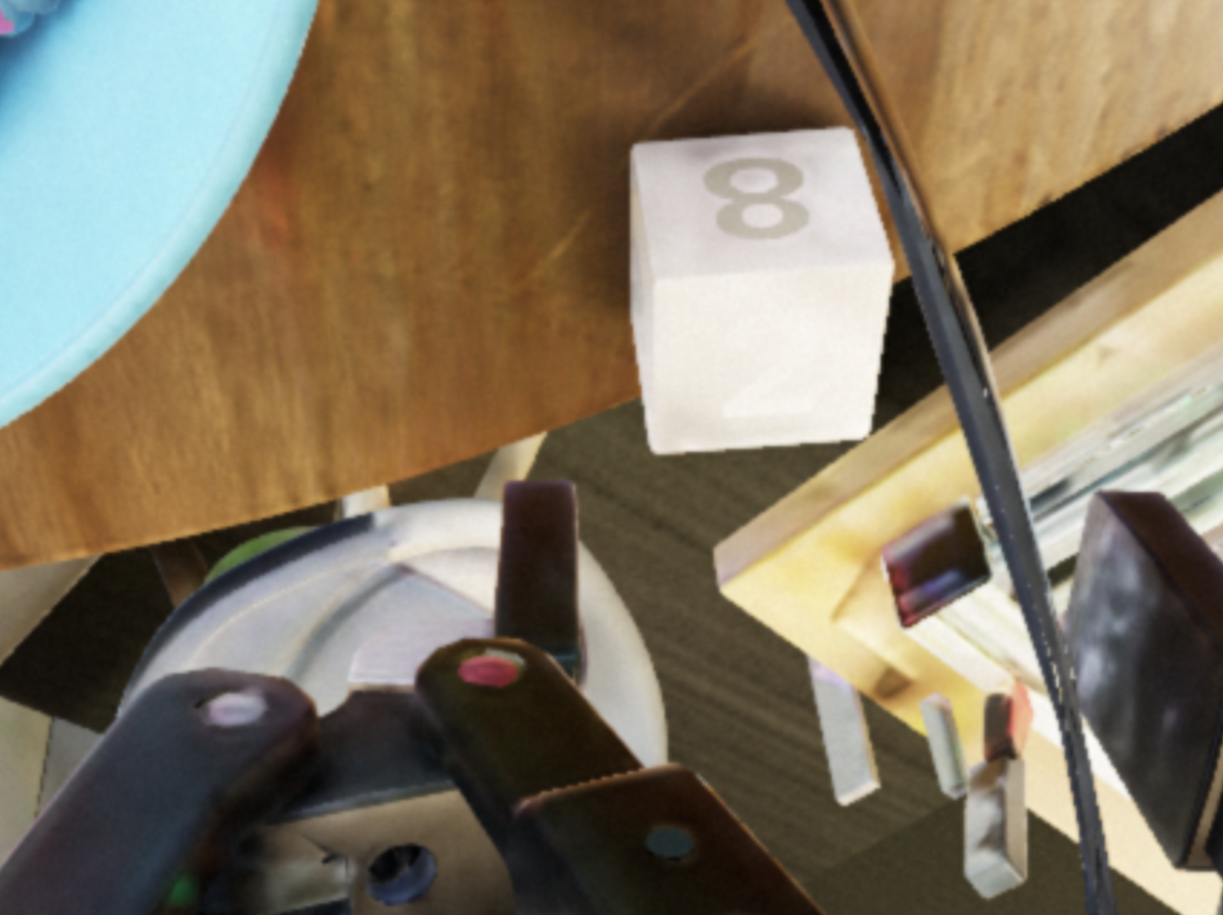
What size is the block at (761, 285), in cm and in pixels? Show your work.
True size ~ 4.0 cm
Endpoints: (750, 135), (774, 445)
Apparent size = sqrt((774 - 750)**2 + (445 - 135)**2) = 311 px
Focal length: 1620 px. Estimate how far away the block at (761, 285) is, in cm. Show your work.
Distance from the camera = focal length * true size / apparent size = 1620 * 4.0 / 311 = 20.8 cm
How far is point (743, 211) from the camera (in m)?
0.202
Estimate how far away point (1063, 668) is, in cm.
8.2
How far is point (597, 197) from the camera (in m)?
0.220
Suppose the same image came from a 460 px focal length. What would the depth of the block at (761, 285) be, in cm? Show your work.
Distance from the camera = focal length * true size / apparent size = 460 * 4.0 / 311 = 5.9 cm
